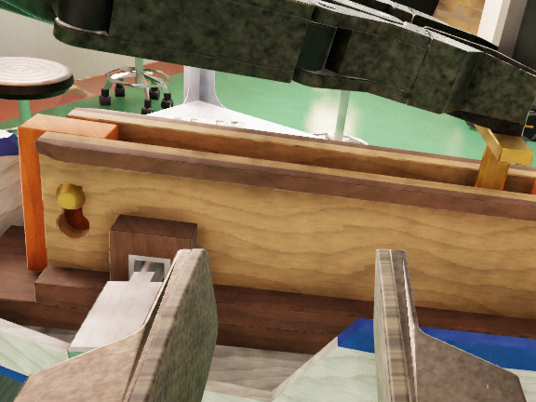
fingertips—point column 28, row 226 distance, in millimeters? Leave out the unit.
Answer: 131
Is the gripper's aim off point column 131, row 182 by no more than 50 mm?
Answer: Nope.
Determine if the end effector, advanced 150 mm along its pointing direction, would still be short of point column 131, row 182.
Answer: Nope.
